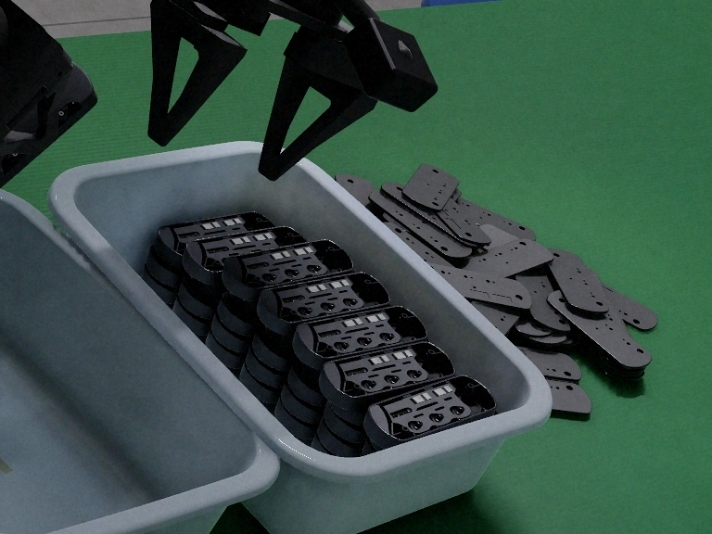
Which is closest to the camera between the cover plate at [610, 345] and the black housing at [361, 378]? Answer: Of the black housing at [361, 378] and the cover plate at [610, 345], the one nearer the lens is the black housing.
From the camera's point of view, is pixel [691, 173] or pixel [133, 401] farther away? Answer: For pixel [133, 401] versus pixel [691, 173], the deeper object is pixel [691, 173].
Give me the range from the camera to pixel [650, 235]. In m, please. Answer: From the lens, pixel [650, 235] is about 1.56 m away.
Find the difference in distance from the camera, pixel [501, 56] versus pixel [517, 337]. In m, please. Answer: The depth of pixel [501, 56] exceeds that of pixel [517, 337] by 0.35 m.
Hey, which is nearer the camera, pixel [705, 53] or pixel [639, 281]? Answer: For pixel [705, 53] versus pixel [639, 281], closer to the camera is pixel [639, 281].
